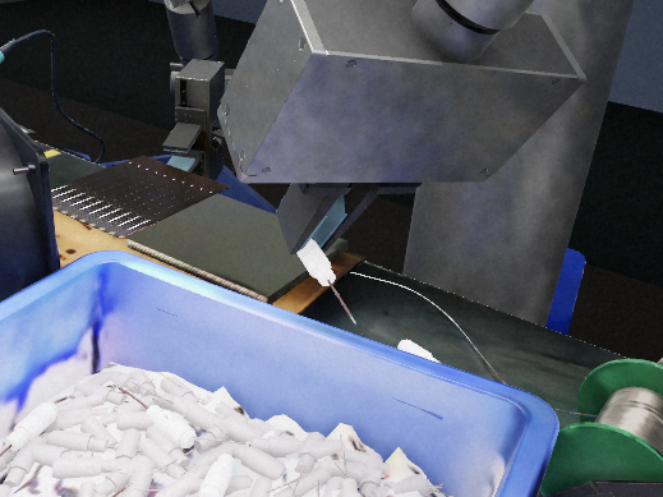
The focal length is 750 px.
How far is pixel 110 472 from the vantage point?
16.30 inches

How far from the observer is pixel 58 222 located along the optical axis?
27.83 inches

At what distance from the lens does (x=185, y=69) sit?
3.061 feet

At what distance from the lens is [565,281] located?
130.3 centimetres

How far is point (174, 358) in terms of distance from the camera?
492 mm

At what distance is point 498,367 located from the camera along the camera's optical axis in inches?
22.58

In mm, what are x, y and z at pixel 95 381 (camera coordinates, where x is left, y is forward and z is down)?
(154, 481, 87)

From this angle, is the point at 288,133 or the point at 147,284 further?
the point at 147,284

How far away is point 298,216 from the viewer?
419 mm

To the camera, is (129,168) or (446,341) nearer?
(446,341)

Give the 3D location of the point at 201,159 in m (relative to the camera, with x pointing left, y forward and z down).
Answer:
(0.165, 0.938, -0.113)

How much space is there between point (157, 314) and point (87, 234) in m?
0.24

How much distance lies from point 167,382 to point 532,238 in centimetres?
36.8

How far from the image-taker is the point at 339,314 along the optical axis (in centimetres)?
61.7

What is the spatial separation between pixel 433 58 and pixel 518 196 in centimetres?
37.4

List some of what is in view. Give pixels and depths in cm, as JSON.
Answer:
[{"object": "white plug", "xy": [317, 266], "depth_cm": 42.3}]

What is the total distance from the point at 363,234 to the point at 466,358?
5.978ft

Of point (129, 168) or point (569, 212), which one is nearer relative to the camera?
point (569, 212)
